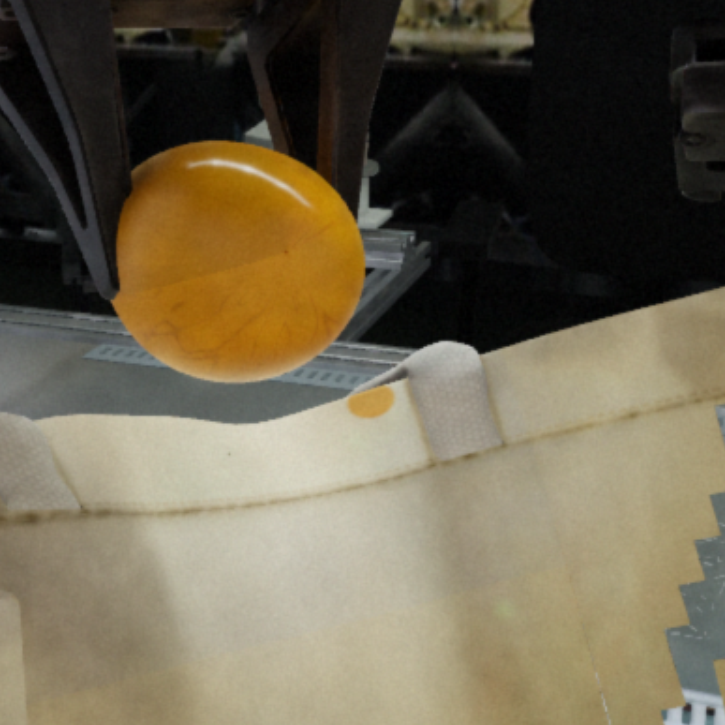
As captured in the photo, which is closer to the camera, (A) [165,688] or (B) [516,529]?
(A) [165,688]

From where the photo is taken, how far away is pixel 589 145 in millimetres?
1934

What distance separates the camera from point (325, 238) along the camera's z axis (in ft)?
0.760

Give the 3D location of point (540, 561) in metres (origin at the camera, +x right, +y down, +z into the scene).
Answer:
(0.055, 0.062, 0.369)

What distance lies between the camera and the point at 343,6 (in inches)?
10.13

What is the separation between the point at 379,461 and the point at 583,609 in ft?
0.254

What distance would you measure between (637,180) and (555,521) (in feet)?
5.403

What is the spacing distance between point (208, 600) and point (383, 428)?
0.095 metres

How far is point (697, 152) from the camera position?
28.7cm

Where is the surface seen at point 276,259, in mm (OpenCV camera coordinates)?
(-16, -20, 227)

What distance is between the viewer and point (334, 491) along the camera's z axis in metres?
0.364

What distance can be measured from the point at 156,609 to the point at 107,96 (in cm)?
12.1

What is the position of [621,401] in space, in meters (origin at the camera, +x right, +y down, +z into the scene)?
(0.076, 0.012, 0.348)

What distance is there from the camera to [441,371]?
37.9cm

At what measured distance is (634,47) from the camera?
6.206 ft

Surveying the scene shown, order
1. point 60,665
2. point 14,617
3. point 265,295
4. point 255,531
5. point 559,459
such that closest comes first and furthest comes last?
point 14,617 < point 265,295 < point 60,665 < point 255,531 < point 559,459

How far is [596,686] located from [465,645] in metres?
0.042

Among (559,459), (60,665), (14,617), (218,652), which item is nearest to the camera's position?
(14,617)

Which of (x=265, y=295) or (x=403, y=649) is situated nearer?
(x=265, y=295)

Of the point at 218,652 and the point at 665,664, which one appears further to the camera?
the point at 665,664

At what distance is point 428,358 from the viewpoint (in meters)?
0.383

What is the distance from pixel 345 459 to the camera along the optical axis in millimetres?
372

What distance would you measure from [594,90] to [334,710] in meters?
1.723
